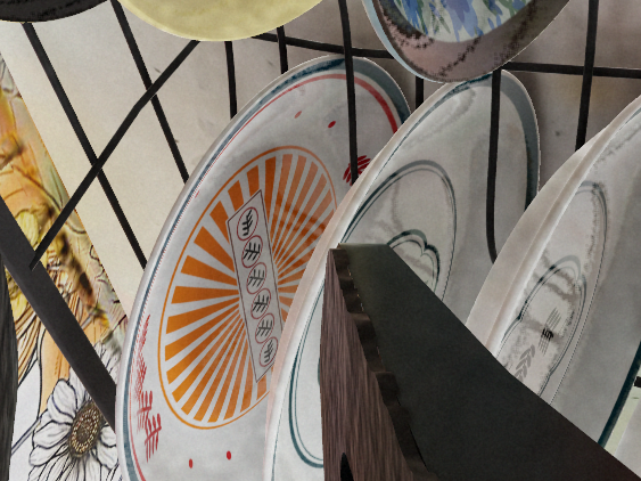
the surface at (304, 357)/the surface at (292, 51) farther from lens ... the surface at (292, 51)
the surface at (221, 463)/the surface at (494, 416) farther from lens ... the surface at (221, 463)
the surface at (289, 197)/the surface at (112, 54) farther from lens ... the surface at (112, 54)
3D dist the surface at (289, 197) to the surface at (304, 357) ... 3.1 inches
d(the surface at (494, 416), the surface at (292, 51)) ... 14.6 inches
